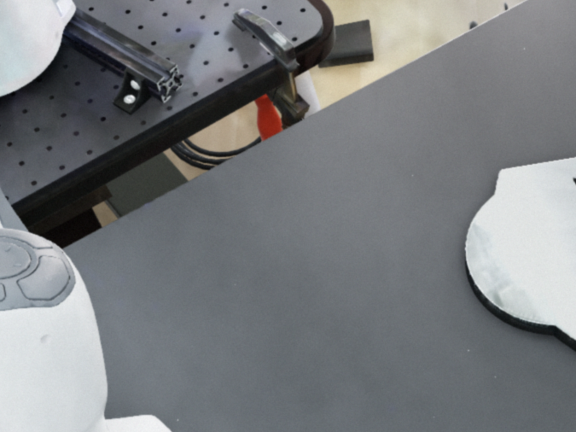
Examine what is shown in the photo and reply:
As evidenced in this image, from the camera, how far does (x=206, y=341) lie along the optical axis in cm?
87.0

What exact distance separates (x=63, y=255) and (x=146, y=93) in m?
0.522

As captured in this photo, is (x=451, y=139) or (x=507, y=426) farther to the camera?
(x=451, y=139)

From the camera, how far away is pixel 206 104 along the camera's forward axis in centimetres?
102.6

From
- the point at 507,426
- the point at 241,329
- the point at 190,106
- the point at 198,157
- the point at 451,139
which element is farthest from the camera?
the point at 198,157

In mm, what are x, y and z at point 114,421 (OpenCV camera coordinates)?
(-104, 123, 614)

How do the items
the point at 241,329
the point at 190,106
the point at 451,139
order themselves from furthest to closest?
the point at 190,106 → the point at 451,139 → the point at 241,329

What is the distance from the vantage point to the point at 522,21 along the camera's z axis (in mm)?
1024

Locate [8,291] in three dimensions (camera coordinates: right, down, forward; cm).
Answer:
(-13.0, 3.5, 47.8)

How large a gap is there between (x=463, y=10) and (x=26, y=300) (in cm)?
170.4

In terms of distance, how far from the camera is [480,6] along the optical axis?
2.047 m

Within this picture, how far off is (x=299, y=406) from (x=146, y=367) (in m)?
0.138

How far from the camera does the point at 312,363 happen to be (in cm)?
84.4

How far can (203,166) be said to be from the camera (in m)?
1.875

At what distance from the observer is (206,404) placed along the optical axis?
0.837 meters

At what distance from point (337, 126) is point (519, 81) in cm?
18.5

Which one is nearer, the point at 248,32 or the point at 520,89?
the point at 520,89

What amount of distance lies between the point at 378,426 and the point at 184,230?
0.263 m

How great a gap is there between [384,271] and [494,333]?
0.112 meters

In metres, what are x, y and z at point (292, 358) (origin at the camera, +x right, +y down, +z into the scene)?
(0.004, 0.119, 0.849)

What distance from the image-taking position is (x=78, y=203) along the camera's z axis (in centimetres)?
110.1

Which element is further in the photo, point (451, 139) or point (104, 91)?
point (104, 91)

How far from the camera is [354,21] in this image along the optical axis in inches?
81.51
